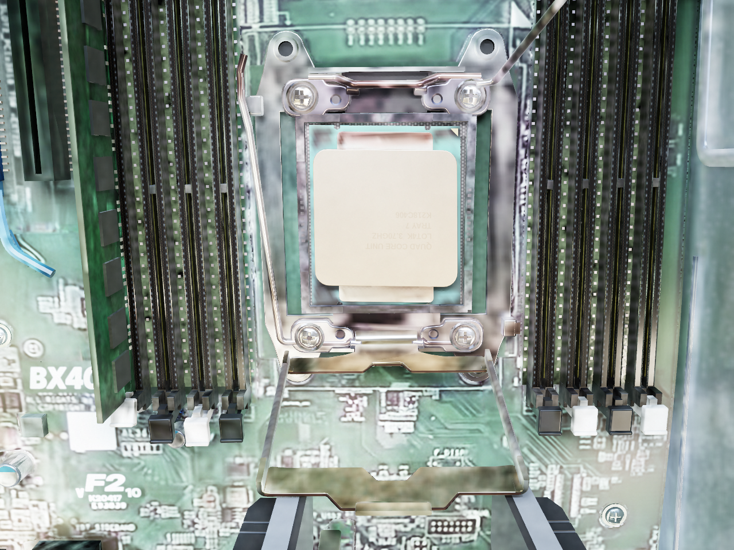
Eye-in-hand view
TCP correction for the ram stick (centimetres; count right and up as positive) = [-8.2, 9.1]
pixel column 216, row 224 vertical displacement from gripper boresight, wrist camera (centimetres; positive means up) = 6.6
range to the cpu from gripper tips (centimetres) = 8.7
